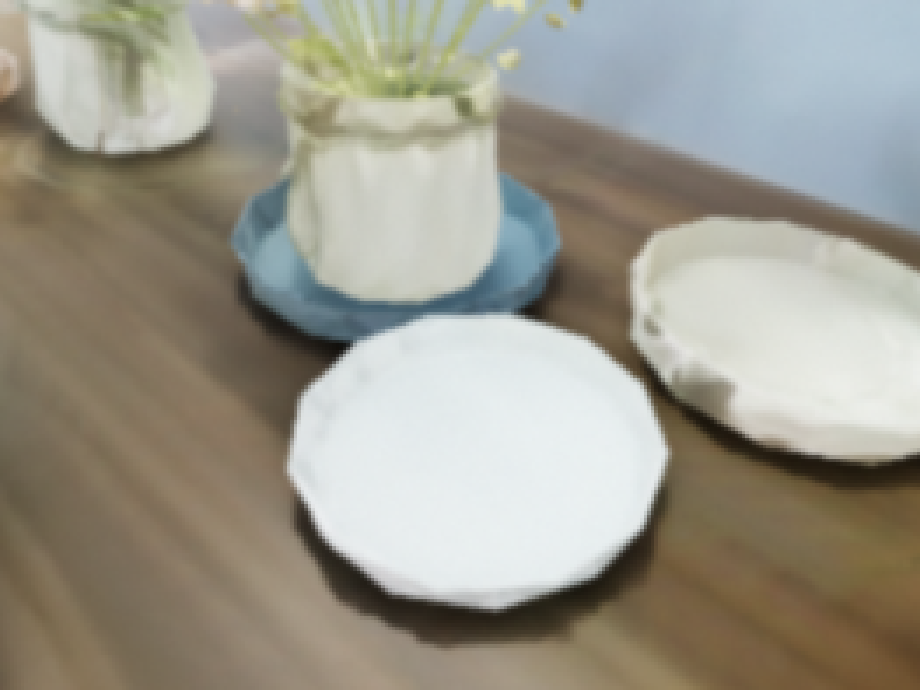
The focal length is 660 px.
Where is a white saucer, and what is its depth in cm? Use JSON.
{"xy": [421, 474], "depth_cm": 19.8}
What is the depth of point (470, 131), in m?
0.24
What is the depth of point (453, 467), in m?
0.20
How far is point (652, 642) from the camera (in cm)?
16.4
